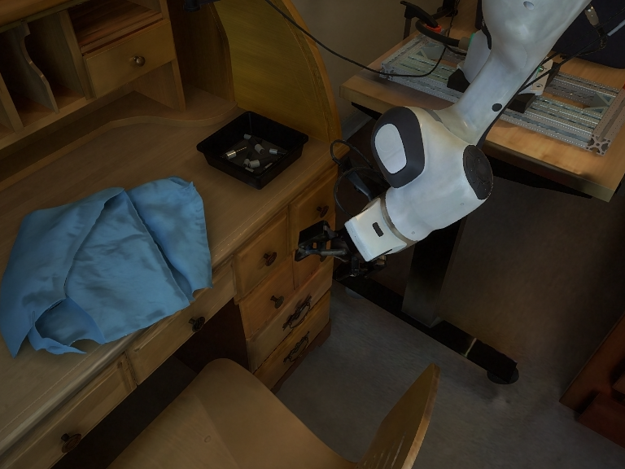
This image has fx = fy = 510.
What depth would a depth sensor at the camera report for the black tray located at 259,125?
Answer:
113.2 cm
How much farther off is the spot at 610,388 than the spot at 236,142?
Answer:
25.4 cm
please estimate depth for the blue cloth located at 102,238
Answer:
86.7 cm
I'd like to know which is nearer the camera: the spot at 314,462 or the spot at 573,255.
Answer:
The spot at 314,462
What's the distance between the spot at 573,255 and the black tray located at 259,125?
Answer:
140.2 cm
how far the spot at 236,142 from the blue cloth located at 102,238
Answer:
38.5 cm
